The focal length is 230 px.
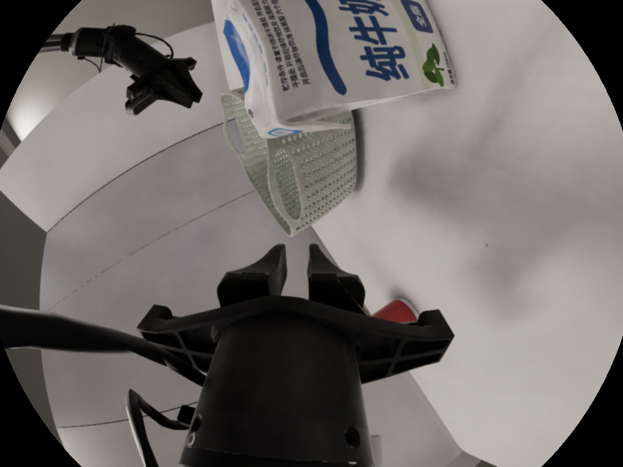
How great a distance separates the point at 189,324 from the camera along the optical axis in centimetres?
7.3

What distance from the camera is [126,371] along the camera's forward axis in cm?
31.9

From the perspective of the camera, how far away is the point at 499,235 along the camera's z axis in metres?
0.110

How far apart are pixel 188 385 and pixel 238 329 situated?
0.434 m

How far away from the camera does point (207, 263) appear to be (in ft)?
1.506

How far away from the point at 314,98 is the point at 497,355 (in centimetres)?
23.9

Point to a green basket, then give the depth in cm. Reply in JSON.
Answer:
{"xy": [336, 172], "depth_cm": 20.0}

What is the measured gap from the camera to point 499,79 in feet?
0.213

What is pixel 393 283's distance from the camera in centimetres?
27.3

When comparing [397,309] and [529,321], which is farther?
[397,309]

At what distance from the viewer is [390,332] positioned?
0.074m

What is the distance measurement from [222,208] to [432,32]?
547 millimetres

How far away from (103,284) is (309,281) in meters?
0.674

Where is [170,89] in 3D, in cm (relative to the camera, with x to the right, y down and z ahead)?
(-22.0, -22.3, 25.2)

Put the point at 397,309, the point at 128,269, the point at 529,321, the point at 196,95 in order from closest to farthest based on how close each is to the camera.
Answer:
the point at 529,321, the point at 397,309, the point at 196,95, the point at 128,269

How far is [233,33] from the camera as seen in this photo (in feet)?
0.222

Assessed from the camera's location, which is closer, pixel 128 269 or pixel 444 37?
pixel 444 37

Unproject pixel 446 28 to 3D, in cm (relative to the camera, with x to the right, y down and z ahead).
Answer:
(7.4, -11.2, 7.1)
